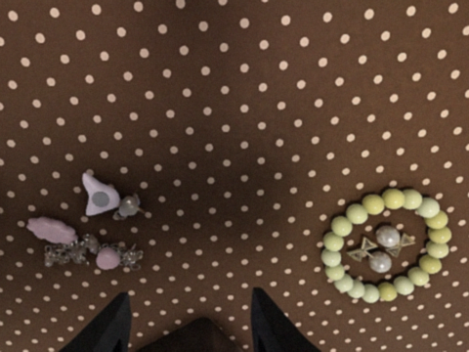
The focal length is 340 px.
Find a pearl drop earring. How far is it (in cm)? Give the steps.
Pixel: (380, 258)
Opposite edges: (360, 247), (384, 271)
Apparent size = sqrt((384 - 360)**2 + (271 - 247)**2) = 34 px
True size ~ 1.8 cm
Depth = focal length * true size / apparent size = 340 * 1.8 / 34 = 18.0 cm
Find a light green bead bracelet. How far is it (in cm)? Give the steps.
Pixel: (430, 218)
Opposite edges: (330, 278), (443, 212)
Apparent size = sqrt((443 - 330)**2 + (278 - 212)**2) = 131 px
True size ~ 6.6 cm
Depth = focal length * true size / apparent size = 340 * 6.6 / 131 = 17.1 cm
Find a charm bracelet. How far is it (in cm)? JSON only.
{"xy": [65, 235], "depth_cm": 17.5}
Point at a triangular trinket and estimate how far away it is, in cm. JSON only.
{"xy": [107, 197], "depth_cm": 16.5}
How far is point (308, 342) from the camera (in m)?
0.080
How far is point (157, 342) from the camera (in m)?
0.212
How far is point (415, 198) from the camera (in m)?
0.165
